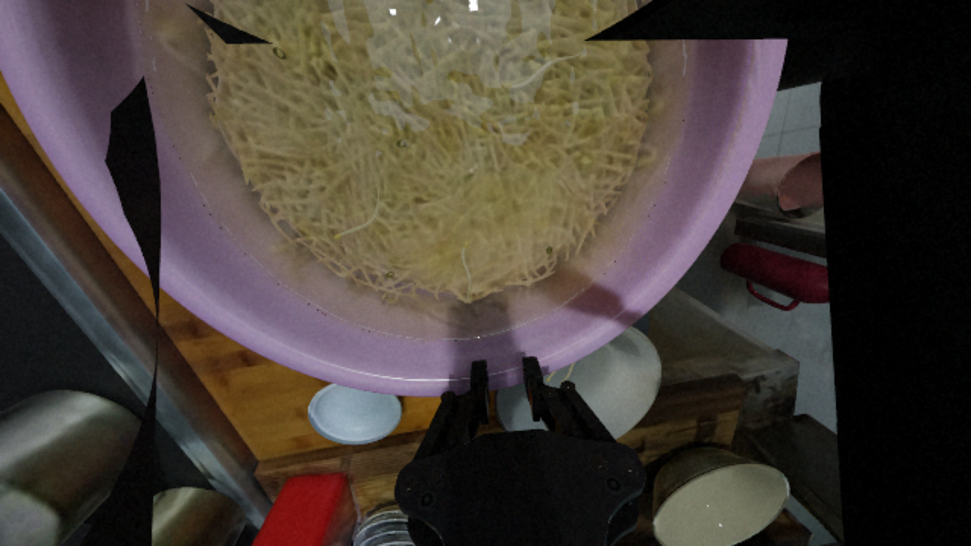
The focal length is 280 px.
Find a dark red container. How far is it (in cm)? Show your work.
Position in the image: (756, 269)
Endpoints: (767, 304), (782, 253)
Apparent size = sqrt((782 - 767)^2 + (304 - 253)^2) = 53 px
True size ≈ 19.4 cm
Depth = focal length * true size / apparent size = 280 * 19.4 / 53 = 102.5 cm
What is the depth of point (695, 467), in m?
0.338
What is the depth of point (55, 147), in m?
0.123
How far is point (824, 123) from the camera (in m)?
0.018
